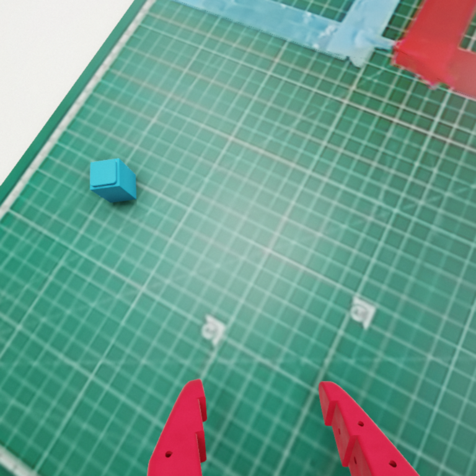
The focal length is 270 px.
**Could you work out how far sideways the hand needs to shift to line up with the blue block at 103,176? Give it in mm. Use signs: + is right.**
-79

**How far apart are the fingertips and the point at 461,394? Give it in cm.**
9.9

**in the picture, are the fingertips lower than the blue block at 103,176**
Yes.

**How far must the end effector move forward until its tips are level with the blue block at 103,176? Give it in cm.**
7.7

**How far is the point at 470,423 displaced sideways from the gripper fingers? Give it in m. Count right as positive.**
+0.093

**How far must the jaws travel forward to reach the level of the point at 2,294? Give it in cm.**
6.4

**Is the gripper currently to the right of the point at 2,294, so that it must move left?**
Yes.

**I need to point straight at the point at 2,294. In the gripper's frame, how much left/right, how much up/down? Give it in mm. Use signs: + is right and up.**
-143, -11

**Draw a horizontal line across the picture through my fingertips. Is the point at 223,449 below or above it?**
Below.

